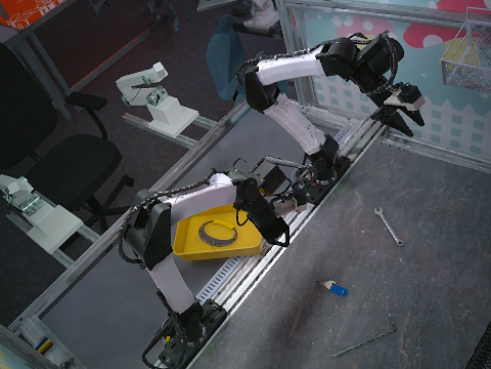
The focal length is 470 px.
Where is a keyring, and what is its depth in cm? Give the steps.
Position in the image: (214, 242)
Endpoints: (199, 236), (236, 230)
Size in pixels = √((236 - 199)² + (236 - 230)²) = 37 px
Real size ≈ 11.7 cm
Distance = focal length · real size / size in pixels = 470 · 11.7 / 37 = 148.6 cm
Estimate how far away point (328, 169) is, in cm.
138.5
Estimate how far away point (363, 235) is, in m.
1.28
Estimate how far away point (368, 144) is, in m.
1.51
